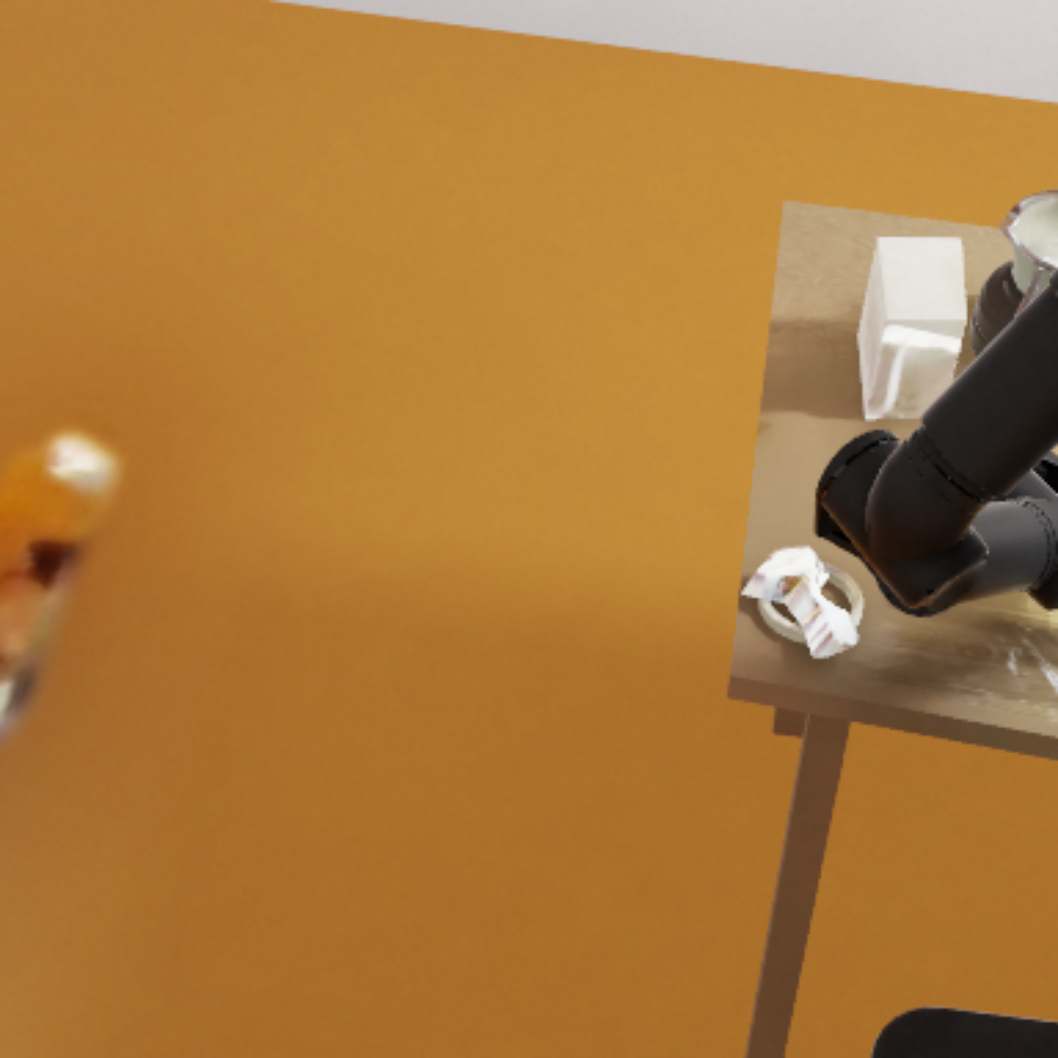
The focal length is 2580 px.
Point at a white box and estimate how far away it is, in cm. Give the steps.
Pixel: (916, 274)
Edge pixels: (911, 236), (911, 418)
Span in the image = 418 - 236 = 182 px
Real span ~ 18.1 cm
Distance = focal length * real span / span in the image = 2580 * 18.1 / 182 = 256.6 cm
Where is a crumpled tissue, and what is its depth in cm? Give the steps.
Pixel: (825, 632)
Edge pixels: (764, 562), (856, 643)
Span in the image = sqrt((856 - 764)**2 + (643 - 562)**2) = 123 px
Real span ~ 11.6 cm
Distance = focal length * real span / span in the image = 2580 * 11.6 / 123 = 243.3 cm
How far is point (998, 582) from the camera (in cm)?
204.0
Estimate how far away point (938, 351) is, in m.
2.523
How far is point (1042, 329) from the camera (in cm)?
179.7
